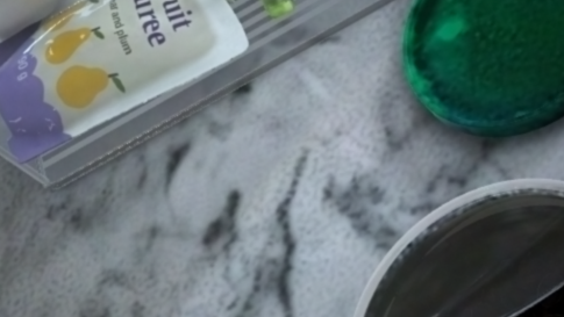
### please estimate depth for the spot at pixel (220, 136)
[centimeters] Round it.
90 centimeters.

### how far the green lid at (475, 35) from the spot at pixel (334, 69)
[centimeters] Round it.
7 centimeters.

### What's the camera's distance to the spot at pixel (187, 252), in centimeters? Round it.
88 centimeters.

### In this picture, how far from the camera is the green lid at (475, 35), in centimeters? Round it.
85 centimeters.

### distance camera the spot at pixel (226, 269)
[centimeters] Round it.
87 centimeters.

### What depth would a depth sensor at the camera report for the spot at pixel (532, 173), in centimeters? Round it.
82 centimeters.

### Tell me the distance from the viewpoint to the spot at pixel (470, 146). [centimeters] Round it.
84 centimeters.

